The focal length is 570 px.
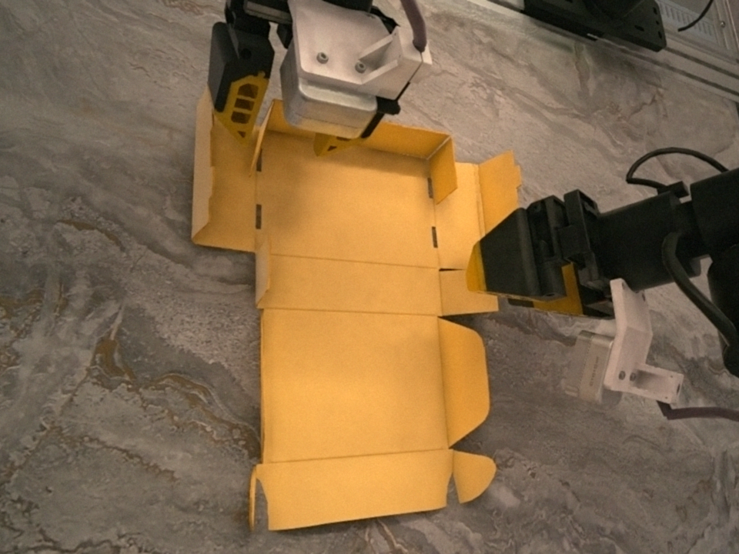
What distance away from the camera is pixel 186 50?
431 millimetres

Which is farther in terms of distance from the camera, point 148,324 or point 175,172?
point 175,172

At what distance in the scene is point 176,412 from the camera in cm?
35.9

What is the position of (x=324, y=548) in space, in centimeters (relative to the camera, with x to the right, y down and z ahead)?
(-2.8, 17.5, 37.1)

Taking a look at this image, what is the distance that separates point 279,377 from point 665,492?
14.59 inches

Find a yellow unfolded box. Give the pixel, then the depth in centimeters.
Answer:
[339, 419], 39.7 centimeters

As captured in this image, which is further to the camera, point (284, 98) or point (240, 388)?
point (240, 388)

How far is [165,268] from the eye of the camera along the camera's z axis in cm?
38.1

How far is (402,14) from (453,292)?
27.0 cm

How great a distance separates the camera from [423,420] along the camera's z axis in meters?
0.421

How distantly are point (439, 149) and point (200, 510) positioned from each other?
1.044ft

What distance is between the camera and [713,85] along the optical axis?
0.743 metres

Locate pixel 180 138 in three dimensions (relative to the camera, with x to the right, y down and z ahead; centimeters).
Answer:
(-13.1, -9.7, 41.0)

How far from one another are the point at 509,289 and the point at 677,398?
129mm

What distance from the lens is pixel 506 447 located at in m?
0.446

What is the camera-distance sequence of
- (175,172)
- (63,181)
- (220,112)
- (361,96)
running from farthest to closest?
(175,172), (63,181), (220,112), (361,96)

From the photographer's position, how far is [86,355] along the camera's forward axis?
349 millimetres

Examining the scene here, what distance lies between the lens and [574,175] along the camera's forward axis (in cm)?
56.6
